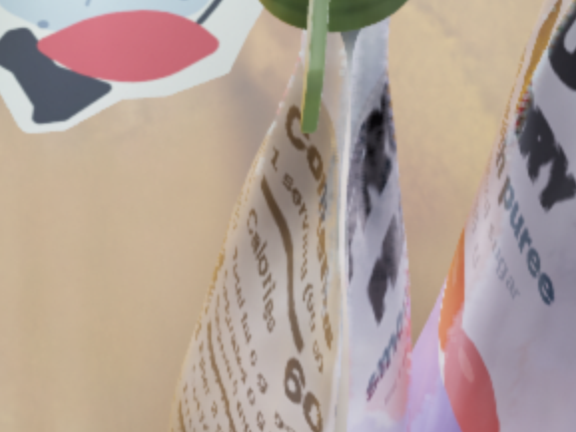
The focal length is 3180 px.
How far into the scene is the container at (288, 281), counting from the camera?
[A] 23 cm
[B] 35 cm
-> [B]
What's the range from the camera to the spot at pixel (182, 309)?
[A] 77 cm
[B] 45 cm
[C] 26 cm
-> [B]
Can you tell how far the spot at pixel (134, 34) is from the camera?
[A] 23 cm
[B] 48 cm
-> [B]
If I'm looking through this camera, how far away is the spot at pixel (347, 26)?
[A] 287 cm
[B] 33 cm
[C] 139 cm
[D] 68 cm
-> [B]
